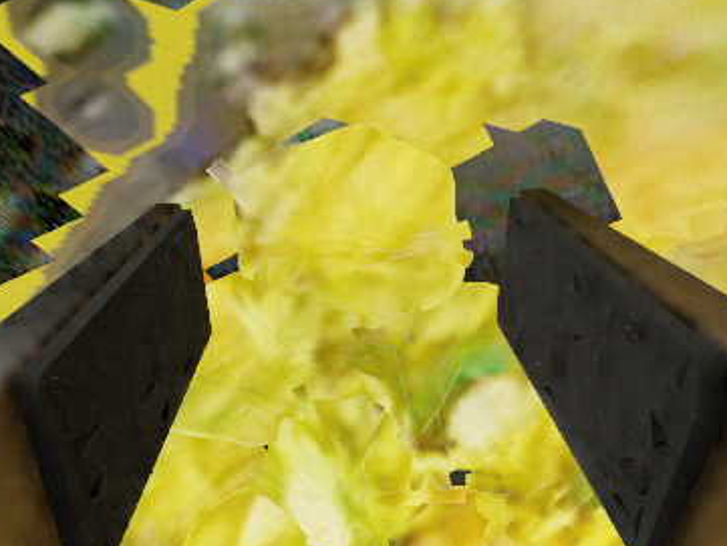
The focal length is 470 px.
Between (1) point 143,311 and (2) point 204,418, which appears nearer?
(1) point 143,311

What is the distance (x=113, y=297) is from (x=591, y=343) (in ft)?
0.169

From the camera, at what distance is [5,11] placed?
0.250 feet

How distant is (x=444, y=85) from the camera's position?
97 millimetres

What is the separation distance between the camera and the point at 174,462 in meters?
0.125

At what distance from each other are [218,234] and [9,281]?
0.047 meters

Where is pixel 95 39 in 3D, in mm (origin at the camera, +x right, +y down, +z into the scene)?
(-52, -44, 83)

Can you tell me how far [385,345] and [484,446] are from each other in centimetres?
3.2

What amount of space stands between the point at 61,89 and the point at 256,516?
0.346 ft

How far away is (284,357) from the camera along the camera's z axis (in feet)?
0.366

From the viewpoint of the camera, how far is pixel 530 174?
0.110 metres

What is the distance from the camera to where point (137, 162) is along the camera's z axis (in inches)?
3.87

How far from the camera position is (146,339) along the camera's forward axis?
56 mm

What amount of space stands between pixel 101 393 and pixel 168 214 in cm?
3.2

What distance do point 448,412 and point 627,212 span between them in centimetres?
5.9

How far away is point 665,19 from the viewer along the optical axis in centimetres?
8.7

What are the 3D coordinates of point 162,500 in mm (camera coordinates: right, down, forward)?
(-55, 59, 125)

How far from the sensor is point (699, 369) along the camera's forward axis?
39 millimetres

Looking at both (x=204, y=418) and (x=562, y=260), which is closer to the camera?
(x=562, y=260)

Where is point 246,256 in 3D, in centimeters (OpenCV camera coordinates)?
(-2.7, -0.4, 10.4)
